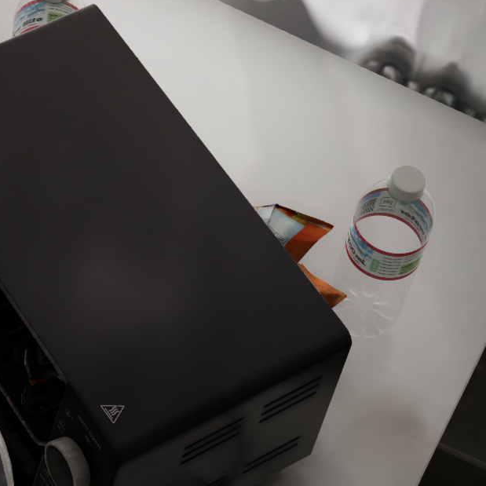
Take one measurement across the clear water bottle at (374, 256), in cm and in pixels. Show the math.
Actual span ≈ 6.2 cm
Opposite edges: (343, 245), (416, 272)
Apparent span = √((416 − 343)² + (272 − 245)²) = 78 px
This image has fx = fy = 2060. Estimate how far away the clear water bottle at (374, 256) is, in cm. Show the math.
Depth = focal length × actual span / apparent span = 2060 × 6.2 / 78 = 163.7 cm
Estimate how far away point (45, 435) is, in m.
1.623
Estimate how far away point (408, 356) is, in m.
1.717
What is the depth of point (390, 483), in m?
1.651
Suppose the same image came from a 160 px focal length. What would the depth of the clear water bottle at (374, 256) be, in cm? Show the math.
Depth = focal length × actual span / apparent span = 160 × 6.2 / 78 = 12.7 cm
